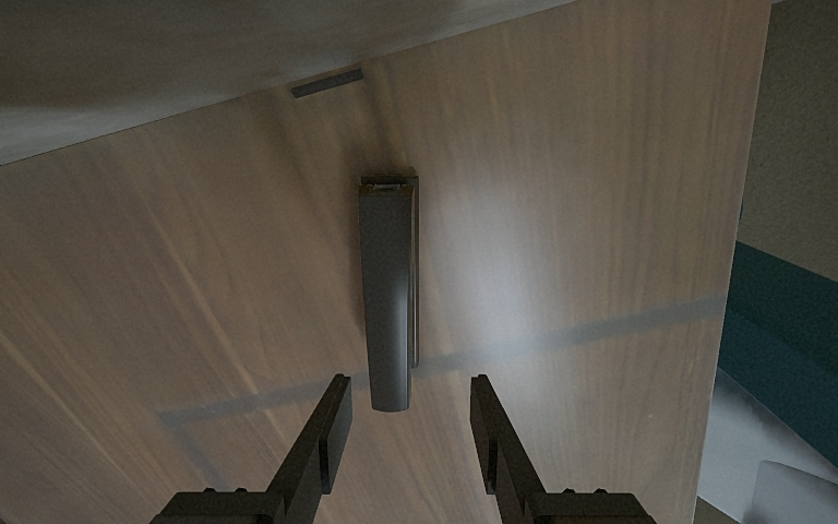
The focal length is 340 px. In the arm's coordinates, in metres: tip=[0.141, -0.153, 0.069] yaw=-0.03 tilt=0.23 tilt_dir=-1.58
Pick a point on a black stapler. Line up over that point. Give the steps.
Black stapler: pixel (386, 343)
Spot straight below the gripper: (413, 292)
Gap right in the image ≈ -0.016 m
Gap up in the image ≈ -0.010 m
Image right, in the arm's axes = (cos(yaw), sin(yaw)) = (cos(-0.03), sin(-0.03)) = (1.000, -0.030)
Image up, in the arm's axes = (-sin(yaw), cos(yaw)) = (0.030, 1.000)
Move = gap right · image right + gap up · image up = -0.016 · (1.000, -0.030) + (-0.010) · (0.030, 1.000) = (-0.016, -0.010) m
Goal = tip + move = (0.141, -0.153) + (-0.016, -0.010) = (0.125, -0.163) m
Distance to move = √((-0.016)² + (-0.010)²) = 0.019 m
Lined up to begin with (within 0.02 m)? 0.019 < 0.02, so yes
